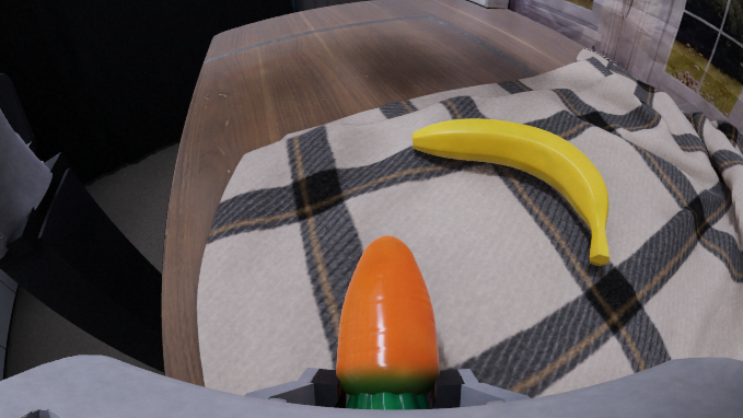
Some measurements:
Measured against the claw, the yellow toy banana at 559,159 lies right.
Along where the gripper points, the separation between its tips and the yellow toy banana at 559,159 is 8 cm.
